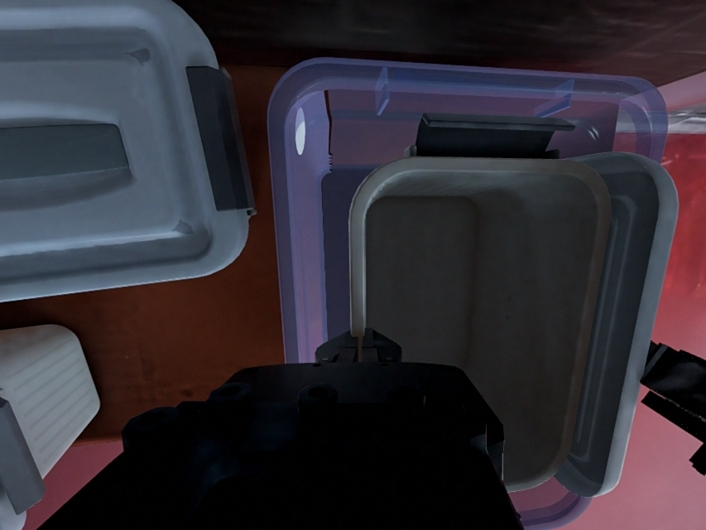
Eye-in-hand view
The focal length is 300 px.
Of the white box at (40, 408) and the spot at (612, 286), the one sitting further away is the white box at (40, 408).
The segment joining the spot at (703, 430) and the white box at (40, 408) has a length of 21.2 inches.
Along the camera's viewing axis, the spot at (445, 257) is 12.0 inches out.
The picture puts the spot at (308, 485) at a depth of 1.5 inches.
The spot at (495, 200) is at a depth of 10.2 inches.
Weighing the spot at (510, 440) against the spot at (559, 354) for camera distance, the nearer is the spot at (559, 354).
